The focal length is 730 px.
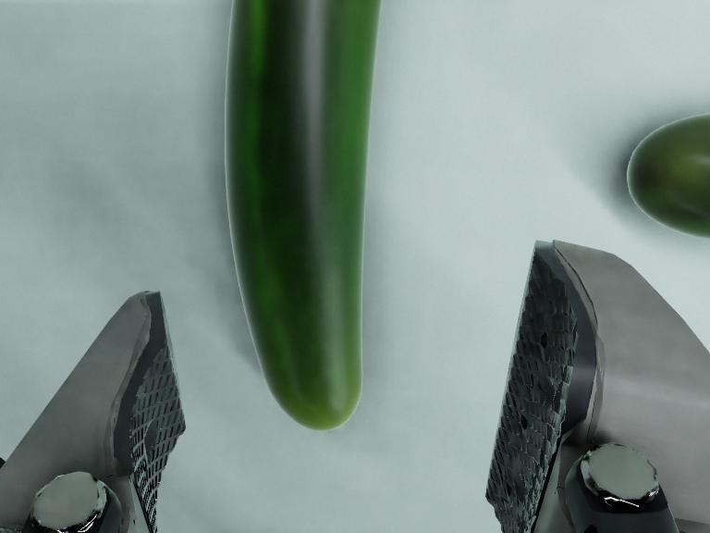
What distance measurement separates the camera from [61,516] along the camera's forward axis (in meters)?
0.078

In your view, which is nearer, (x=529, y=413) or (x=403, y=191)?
(x=529, y=413)

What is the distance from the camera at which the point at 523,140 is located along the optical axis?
0.196 metres

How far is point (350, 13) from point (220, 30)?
50 millimetres

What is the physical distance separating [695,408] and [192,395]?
0.183 m

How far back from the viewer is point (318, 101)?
0.538 feet

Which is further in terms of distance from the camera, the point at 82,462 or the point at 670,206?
the point at 670,206

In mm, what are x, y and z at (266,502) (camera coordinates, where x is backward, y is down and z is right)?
(-250, 81, -30)

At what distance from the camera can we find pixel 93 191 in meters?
0.217

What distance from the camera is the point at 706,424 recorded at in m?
0.082

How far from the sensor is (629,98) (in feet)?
0.618

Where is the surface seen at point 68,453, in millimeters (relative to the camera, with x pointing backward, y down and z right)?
(-95, 24, -37)

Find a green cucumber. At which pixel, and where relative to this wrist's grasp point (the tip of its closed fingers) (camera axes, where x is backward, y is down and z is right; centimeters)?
(315, 232), offset (-4.3, -1.4, -0.7)

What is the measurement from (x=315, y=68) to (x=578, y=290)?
0.299ft

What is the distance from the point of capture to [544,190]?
200 millimetres

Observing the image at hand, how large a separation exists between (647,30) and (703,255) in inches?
2.48

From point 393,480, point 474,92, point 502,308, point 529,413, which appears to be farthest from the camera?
point 393,480

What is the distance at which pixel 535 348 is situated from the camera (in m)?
0.104
